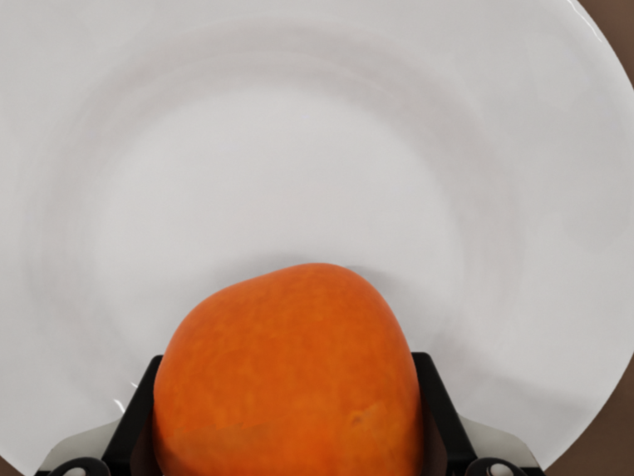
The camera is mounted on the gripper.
What is the direct line distance between the point at (x=127, y=275) and the orange fruit at (x=317, y=414)?
a: 10 centimetres
b: 28 centimetres
c: 20 centimetres
d: 14 centimetres
=> a
Depth to the orange fruit at (x=317, y=414), please.
a: 13 centimetres
b: 9 centimetres
c: 6 centimetres
=> b
The point at (x=213, y=412): less than 6.9 centimetres from camera?
a: No
b: Yes
=> a
I'm trying to tell which is farther from the camera, the point at (x=127, y=275) or the point at (x=598, y=189).
a: the point at (x=598, y=189)
b: the point at (x=127, y=275)
=> b
Camera distance of the point at (x=107, y=443)?
a: 1 centimetre
b: 2 centimetres
c: 9 centimetres
d: 4 centimetres
=> c
What's the 3D distance the point at (x=20, y=407) to the point at (x=107, y=443)?
a: 4 centimetres
b: 9 centimetres
c: 2 centimetres
=> b
Let me know how far beyond the point at (x=593, y=99) the point at (x=508, y=254) sits along the viewing direction.
a: 5 centimetres
b: 3 centimetres
c: 7 centimetres
=> b
